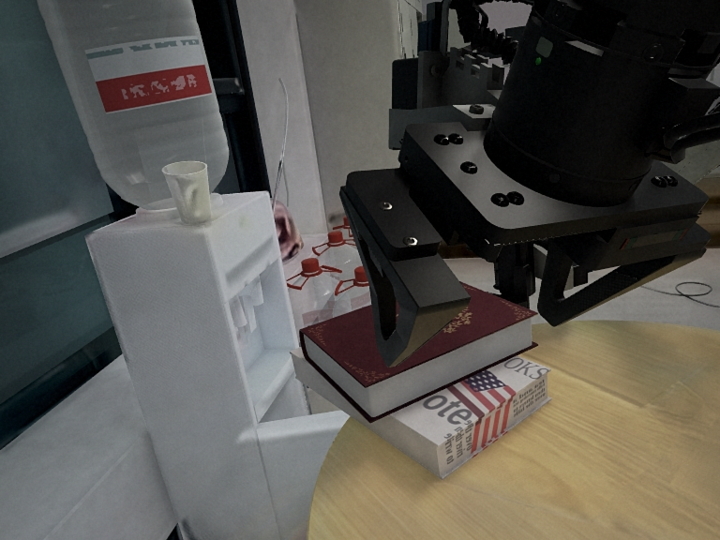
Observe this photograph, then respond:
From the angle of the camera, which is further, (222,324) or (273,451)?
(273,451)

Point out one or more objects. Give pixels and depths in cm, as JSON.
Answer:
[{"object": "thick white book", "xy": [466, 430], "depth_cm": 47.0}, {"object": "small white cup", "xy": [197, 195], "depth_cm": 92.5}]

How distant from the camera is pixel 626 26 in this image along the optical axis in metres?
0.135

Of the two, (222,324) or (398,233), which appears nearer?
(398,233)

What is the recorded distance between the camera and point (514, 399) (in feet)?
1.667

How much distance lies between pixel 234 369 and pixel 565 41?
3.278 feet

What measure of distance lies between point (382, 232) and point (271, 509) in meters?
1.169

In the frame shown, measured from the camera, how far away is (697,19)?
130mm

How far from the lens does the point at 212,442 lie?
3.720ft

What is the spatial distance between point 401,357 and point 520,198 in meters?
0.088

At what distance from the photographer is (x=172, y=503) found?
1.224 m

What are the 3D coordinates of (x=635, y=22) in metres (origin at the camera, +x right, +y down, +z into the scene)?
(0.072, -0.065, 0.133)

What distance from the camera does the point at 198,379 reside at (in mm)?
1078

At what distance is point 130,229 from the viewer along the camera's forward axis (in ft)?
3.252

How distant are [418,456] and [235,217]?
718 mm

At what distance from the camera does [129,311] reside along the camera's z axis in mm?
1047

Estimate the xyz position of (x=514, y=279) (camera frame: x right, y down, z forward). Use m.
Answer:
(0.222, 0.014, 0.730)

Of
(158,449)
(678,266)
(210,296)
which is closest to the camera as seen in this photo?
(678,266)
